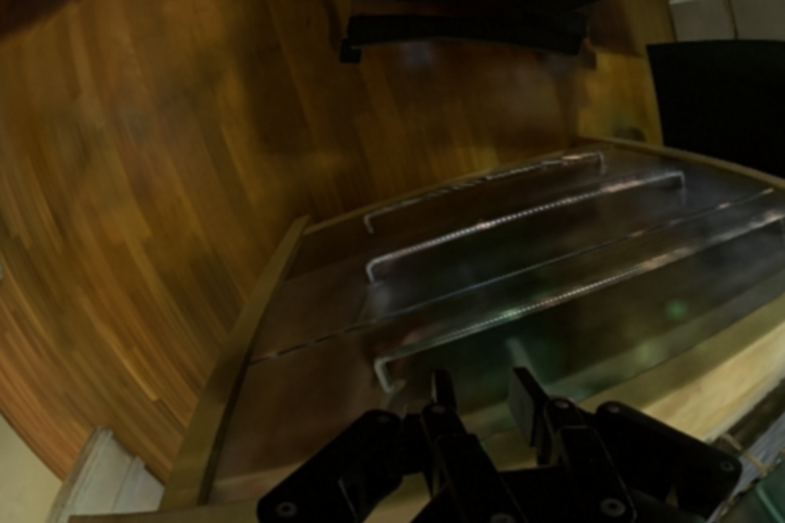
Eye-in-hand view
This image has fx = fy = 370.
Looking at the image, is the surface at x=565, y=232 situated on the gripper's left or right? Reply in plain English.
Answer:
To bring the tool in line with the surface at x=565, y=232, nudge it right.
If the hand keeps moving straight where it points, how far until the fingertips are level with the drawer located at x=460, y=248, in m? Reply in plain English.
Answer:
Projected onto the approach axis, the distance from the fingertips to the drawer located at x=460, y=248 comes to 0.328 m.
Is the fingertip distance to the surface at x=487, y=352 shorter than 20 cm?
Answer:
Yep.
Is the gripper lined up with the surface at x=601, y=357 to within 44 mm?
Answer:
Nope.
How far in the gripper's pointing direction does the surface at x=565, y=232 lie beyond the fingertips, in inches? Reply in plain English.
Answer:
The gripper's remaining advance to be level with the surface at x=565, y=232 is 11.3 in.
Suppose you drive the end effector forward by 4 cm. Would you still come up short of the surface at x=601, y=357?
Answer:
Yep.
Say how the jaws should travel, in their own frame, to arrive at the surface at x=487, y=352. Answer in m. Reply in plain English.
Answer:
Using the gripper's own axes, the move from the fingertips to the surface at x=487, y=352 is 0.029 m right, 0.029 m down and 0.118 m forward.
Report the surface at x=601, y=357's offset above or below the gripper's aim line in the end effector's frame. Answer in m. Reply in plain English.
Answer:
The up/down move of the end effector in its own frame that lines it up with the surface at x=601, y=357 is 0.019 m down.
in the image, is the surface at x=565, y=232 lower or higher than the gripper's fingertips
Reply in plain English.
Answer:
The surface at x=565, y=232 is higher in the image.
